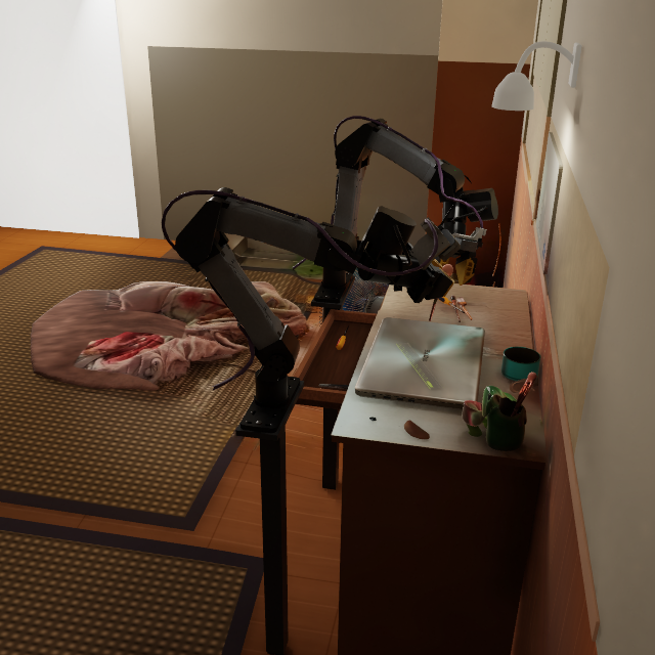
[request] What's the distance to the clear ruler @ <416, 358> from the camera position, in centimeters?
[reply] 160 cm
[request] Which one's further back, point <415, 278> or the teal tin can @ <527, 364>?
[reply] the teal tin can @ <527, 364>
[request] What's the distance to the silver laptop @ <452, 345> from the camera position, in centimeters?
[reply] 166 cm
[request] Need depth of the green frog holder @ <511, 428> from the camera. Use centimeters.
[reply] 131 cm
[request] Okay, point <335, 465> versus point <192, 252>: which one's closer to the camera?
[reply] point <192, 252>
